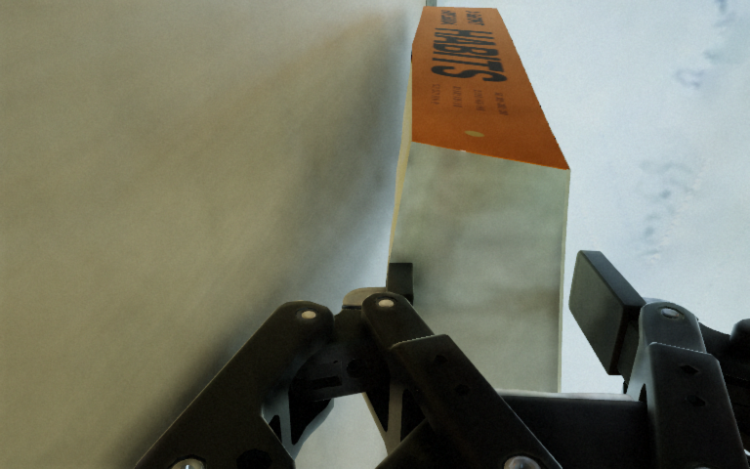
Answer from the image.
Input: In which lateral direction, left or right, does the surface at (612, 199) sit relative to the gripper?
Output: right
Input: How much do the fingers need to go left or right to get in line with the surface at (748, 149)?
Output: 0.263 m right
Input: I need to center on the surface at (660, 115). Shift left or right?
Output: right
Input: How far ahead of the fingertips is the surface at (748, 149), measured along the gripper's pointing direction?
Output: approximately 0.284 m
